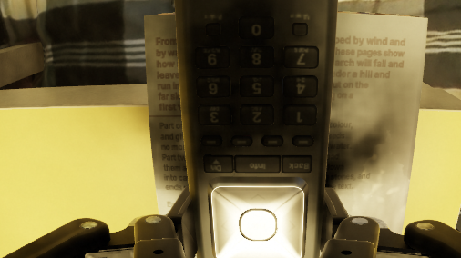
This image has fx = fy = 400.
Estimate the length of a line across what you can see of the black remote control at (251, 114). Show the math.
Real span ≈ 4.8 cm
Endpoints: (181, 116), (330, 113)
Span in pixels = sqrt((330 - 181)^2 + (116 - 113)^2) = 149 px
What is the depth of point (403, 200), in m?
0.163
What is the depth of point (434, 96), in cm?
20.2
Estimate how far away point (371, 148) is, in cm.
15.5
